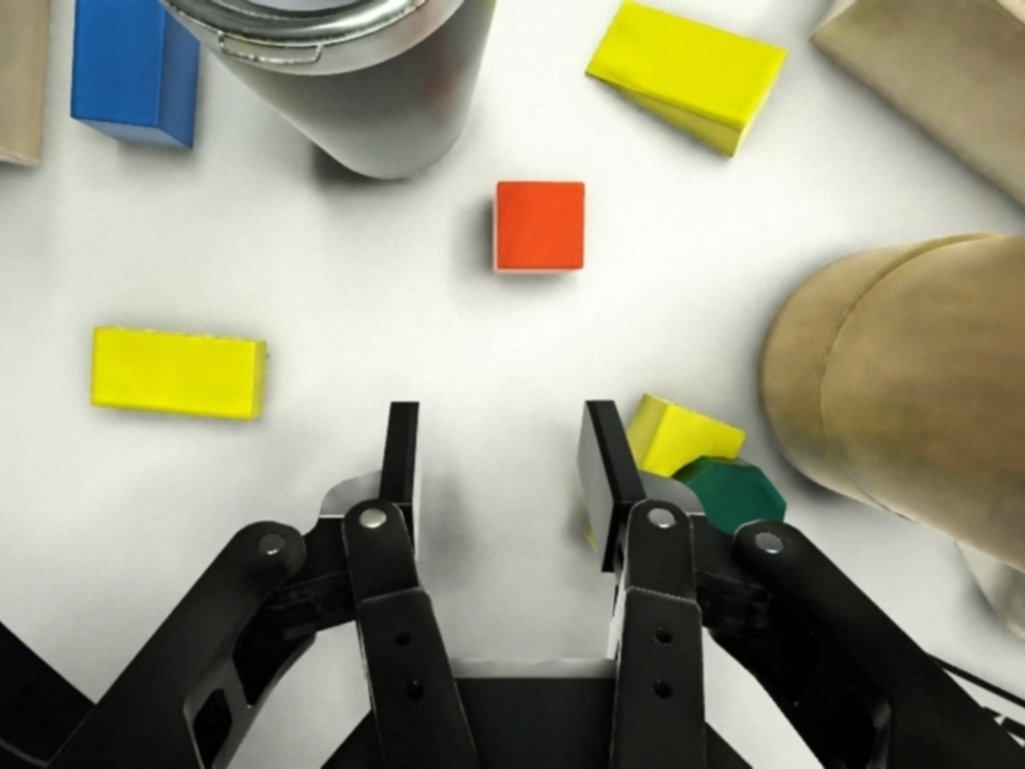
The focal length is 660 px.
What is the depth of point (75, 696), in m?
1.02
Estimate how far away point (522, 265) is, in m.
0.22
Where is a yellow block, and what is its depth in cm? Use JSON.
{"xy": [120, 382], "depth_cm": 24.2}
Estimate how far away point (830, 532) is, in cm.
26.2
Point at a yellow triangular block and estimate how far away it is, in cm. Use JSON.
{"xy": [671, 62], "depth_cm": 23.1}
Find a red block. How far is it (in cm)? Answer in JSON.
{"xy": [547, 232], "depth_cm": 22.0}
